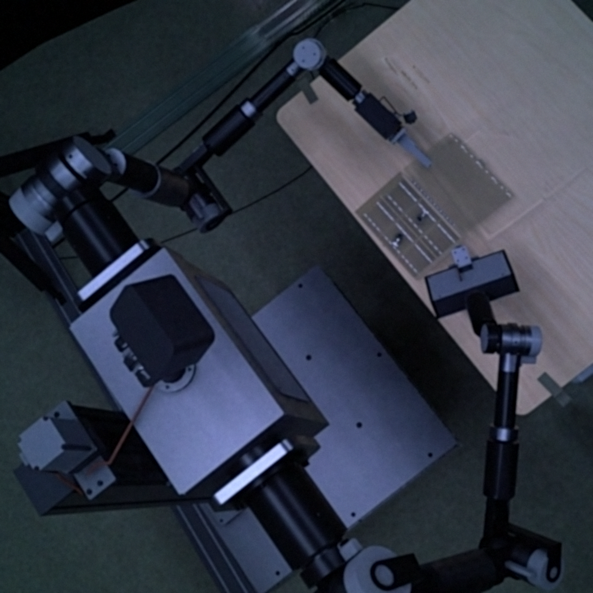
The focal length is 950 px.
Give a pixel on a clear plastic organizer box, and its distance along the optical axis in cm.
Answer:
(438, 187), 184.9 cm

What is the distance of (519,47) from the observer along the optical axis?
189.4 cm

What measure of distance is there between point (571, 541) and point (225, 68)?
1.56 meters

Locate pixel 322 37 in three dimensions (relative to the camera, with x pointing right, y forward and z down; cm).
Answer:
(7.2, 267.6, -72.6)

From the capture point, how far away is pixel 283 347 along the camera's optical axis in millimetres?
2138

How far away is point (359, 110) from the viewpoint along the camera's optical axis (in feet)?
5.77

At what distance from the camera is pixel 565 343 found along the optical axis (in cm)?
177.1

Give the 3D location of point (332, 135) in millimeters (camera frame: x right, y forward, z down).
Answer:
(74, 1961, -330)

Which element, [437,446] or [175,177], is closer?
[175,177]

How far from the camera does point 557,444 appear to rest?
232.5 cm

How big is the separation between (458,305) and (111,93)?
1526 mm

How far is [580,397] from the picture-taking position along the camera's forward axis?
7.649 ft

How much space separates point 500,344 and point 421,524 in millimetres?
949

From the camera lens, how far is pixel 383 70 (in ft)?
6.42

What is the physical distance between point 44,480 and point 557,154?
112.0cm

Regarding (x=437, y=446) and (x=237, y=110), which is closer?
(x=237, y=110)

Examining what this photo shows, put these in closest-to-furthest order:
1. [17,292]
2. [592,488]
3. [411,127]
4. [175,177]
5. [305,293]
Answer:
[175,177], [411,127], [305,293], [592,488], [17,292]

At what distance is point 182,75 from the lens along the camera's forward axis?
276.3 cm
